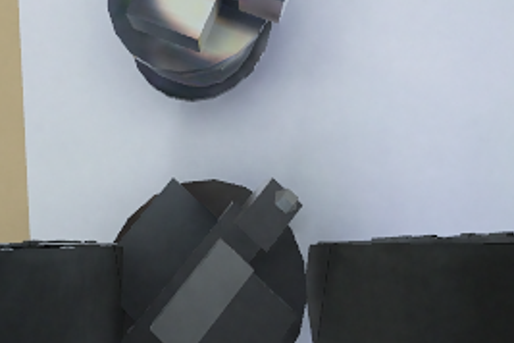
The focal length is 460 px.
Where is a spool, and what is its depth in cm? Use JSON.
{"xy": [203, 316], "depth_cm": 6.4}
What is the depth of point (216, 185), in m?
0.07
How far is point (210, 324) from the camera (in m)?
0.06
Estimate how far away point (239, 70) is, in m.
0.10
